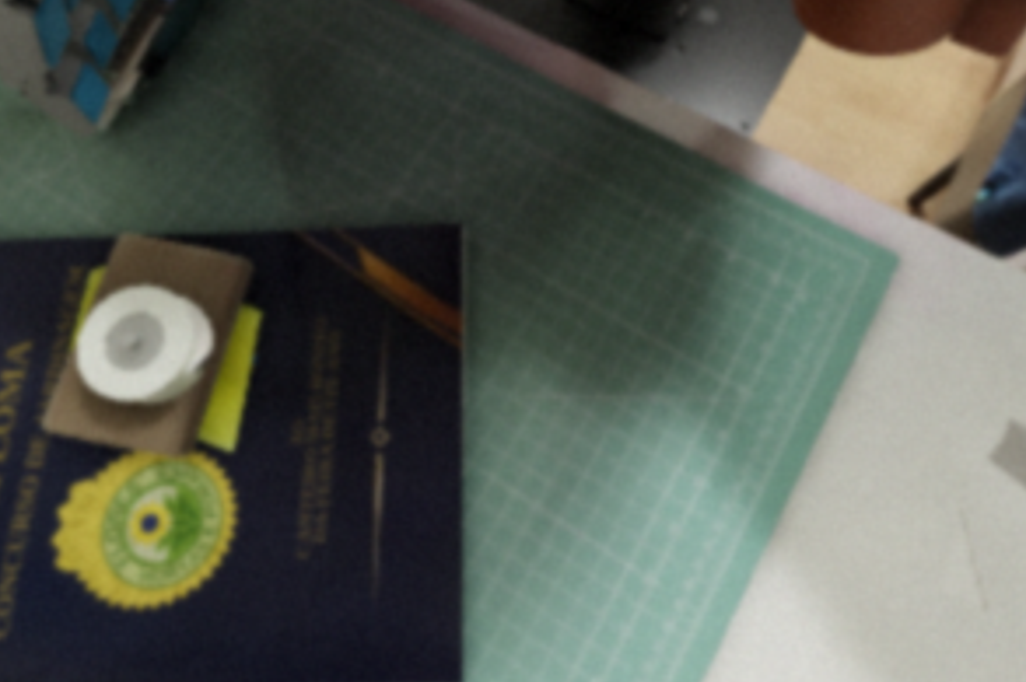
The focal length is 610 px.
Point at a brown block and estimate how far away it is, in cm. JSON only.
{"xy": [96, 417], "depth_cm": 29.6}
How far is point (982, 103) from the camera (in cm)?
125.0
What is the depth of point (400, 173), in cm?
35.3
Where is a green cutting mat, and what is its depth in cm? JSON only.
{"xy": [737, 323], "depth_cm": 32.3}
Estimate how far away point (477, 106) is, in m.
0.36
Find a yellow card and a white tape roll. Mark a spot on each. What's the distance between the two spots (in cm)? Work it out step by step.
Yellow card: at (239, 361), depth ~ 31.7 cm
White tape roll: at (148, 334), depth ~ 28.8 cm
Offset in the image plane ~ 3.5 cm
Depth offset = 31.7 - 28.8 = 2.9 cm
Total distance = sqrt(offset in the image plane**2 + depth offset**2) = sqrt(3.5**2 + 2.9**2) = 4.5 cm
